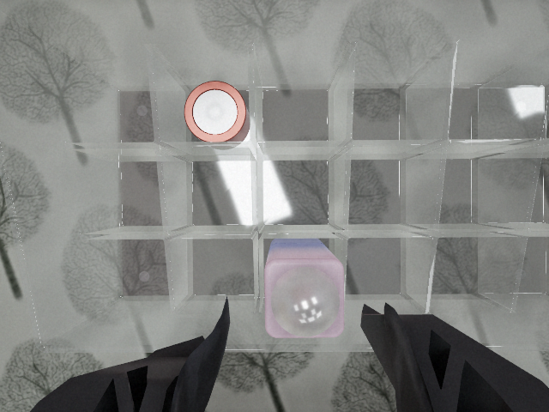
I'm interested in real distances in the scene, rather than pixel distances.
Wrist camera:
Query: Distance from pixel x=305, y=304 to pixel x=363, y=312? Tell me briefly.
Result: Straight line: 1.4 cm.
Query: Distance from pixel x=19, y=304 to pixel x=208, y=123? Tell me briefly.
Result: Straight line: 11.3 cm.
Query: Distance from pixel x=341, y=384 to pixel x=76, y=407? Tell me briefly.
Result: Straight line: 14.4 cm.
